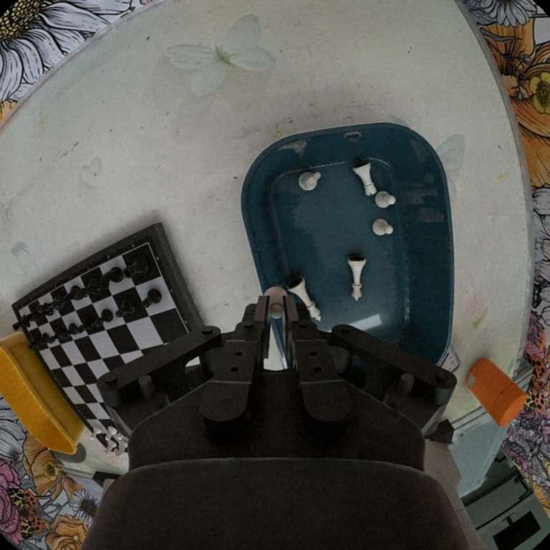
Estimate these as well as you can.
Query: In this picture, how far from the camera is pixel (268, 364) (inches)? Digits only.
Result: 11.4
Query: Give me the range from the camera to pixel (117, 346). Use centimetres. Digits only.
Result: 26.6
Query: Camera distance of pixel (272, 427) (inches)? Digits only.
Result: 2.4
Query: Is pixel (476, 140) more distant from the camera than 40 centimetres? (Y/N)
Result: N
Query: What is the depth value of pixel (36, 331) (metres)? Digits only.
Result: 0.265
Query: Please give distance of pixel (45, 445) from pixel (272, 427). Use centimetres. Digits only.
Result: 59.6
